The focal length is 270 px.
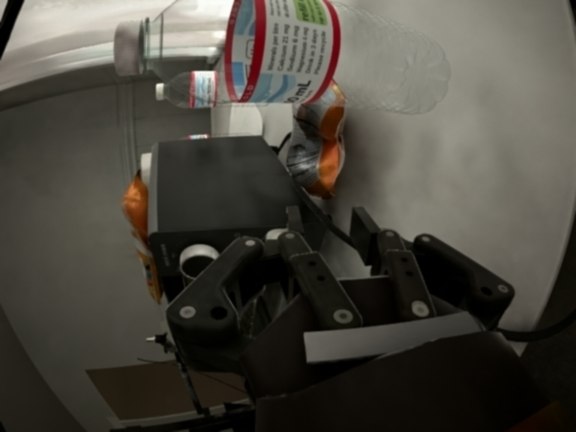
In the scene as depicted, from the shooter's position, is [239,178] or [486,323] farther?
[239,178]

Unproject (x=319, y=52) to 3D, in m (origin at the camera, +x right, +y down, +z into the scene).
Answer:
(0.014, -0.071, 0.101)

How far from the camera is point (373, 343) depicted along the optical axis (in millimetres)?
61

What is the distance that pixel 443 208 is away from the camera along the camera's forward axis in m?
0.171

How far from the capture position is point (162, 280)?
0.291 metres

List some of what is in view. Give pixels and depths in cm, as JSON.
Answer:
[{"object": "orange packet", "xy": [313, 153], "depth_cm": 25.0}, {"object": "clear water bottle", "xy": [261, 70], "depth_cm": 9.9}]

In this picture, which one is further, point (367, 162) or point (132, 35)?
point (367, 162)

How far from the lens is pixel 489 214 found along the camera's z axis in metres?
0.136

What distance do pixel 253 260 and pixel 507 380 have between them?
0.099 meters

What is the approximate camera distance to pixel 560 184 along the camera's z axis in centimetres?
8.9

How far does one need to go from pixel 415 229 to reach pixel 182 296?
18.1cm

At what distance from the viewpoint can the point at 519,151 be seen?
111 mm

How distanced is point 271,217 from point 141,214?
0.160 metres

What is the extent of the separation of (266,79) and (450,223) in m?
0.153

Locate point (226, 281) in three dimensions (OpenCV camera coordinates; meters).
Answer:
(-0.022, 0.024, 0.093)

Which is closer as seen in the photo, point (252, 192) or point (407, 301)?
point (407, 301)

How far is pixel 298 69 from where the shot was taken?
104 mm

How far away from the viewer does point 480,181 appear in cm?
14.0
